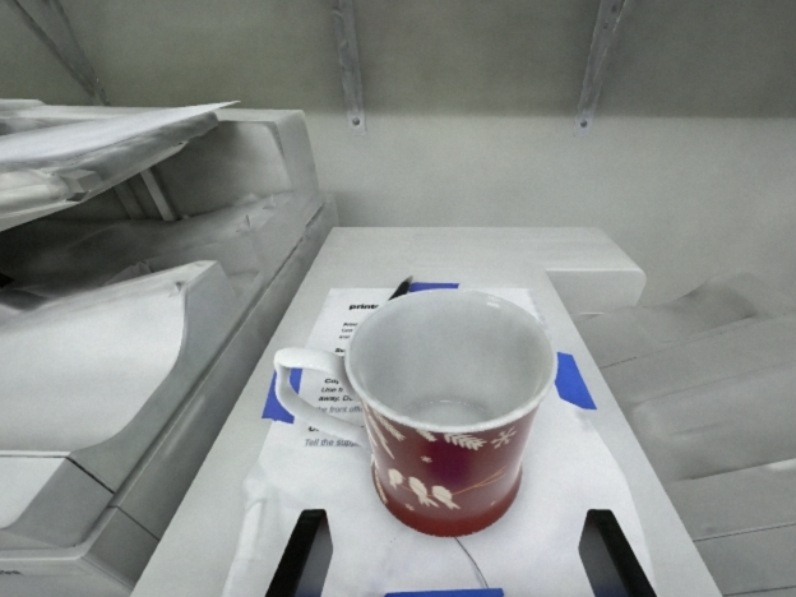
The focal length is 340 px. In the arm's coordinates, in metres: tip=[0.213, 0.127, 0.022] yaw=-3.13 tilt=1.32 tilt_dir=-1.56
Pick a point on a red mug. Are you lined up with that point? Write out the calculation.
Red mug: pixel (434, 369)
Where the gripper would land if it went straight down: (449, 559)
Gap right in the image ≈ -0.009 m
Gap up in the image ≈ 0.094 m
Image right, in the arm's axes = (cos(yaw), sin(yaw)) = (cos(-3.13), sin(-3.13)) = (-1.000, -0.012)
Image up, in the arm's axes = (-sin(yaw), cos(yaw)) = (0.012, -1.000)
Move = gap right × image right + gap up × image up = -0.009 × (-1.000, -0.012) + 0.094 × (0.012, -1.000) = (0.010, -0.094) m
New position = tip + move = (0.213, 0.127) + (0.010, -0.094) = (0.223, 0.033) m
Distance to move = √(0.010² + (-0.094)²) = 0.095 m
Lined up (within 0.02 m)? 0.095 ≥ 0.02, so no
